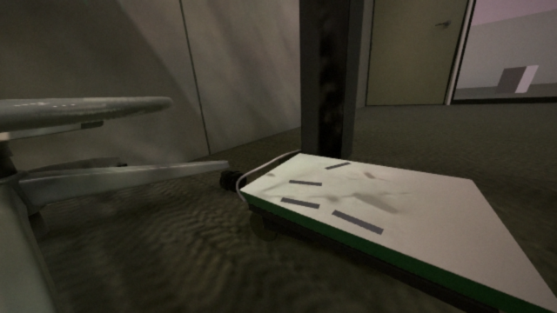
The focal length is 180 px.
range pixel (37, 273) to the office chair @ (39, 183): 20.3 cm
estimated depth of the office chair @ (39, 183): 27.8 cm
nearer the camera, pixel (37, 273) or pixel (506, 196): pixel (37, 273)
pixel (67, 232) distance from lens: 39.7 cm
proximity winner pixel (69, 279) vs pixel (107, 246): pixel (69, 279)
